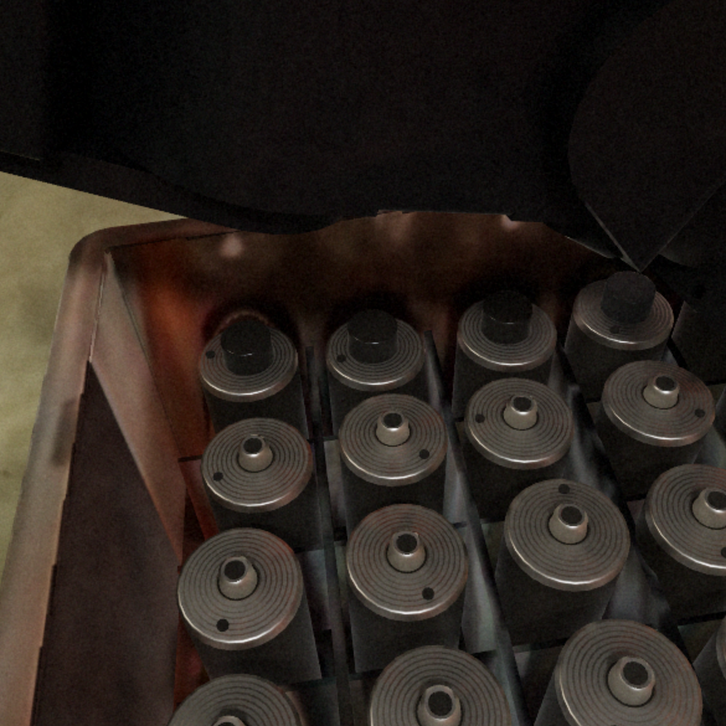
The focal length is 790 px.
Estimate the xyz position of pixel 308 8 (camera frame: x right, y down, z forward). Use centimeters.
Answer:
(-0.7, -4.8, 10.6)

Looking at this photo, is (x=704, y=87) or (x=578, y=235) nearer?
(x=704, y=87)

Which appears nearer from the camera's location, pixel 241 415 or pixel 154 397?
pixel 241 415

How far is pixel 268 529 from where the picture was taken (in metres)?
0.236

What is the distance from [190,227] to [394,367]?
0.080 m

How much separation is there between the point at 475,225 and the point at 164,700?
0.186 meters

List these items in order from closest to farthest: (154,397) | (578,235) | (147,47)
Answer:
(147,47), (578,235), (154,397)

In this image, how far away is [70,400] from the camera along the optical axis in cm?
20.6

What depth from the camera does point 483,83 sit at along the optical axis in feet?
0.409

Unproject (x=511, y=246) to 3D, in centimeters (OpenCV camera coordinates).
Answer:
(5.1, -4.0, 27.2)

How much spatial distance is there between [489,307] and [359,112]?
153 mm

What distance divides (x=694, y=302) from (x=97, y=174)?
154 millimetres

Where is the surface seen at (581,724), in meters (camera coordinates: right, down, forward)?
(0.051, 0.084, 0.184)

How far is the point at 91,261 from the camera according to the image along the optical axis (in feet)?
0.800

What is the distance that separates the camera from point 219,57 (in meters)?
0.110

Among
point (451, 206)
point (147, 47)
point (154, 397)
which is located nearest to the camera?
point (147, 47)

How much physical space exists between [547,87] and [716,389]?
0.616 ft

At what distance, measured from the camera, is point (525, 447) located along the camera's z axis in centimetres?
23.8

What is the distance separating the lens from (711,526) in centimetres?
21.7

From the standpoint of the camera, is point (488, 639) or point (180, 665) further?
point (180, 665)

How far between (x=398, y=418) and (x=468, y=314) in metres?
0.058

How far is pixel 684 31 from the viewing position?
122mm

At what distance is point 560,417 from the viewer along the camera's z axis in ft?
0.803
